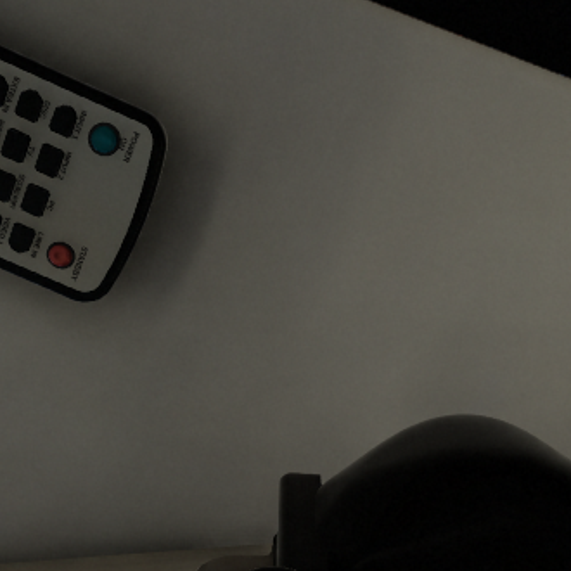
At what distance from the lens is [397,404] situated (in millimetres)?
276

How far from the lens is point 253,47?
0.26 metres

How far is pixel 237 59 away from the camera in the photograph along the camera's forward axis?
257mm

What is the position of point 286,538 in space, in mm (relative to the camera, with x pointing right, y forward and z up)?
(0, 137, -37)

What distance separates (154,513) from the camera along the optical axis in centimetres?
28.3

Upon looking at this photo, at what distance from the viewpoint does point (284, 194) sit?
26.4 cm

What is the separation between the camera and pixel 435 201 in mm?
264

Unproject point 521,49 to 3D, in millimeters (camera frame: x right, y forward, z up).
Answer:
(235, 985, 232)

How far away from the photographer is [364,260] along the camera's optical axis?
26.7cm

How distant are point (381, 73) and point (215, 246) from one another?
0.06 metres

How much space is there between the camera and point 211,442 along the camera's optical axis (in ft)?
0.91

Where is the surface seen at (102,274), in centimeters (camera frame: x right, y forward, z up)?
(-4.6, 24.7, 0.2)

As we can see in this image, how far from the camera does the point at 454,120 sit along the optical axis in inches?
10.22
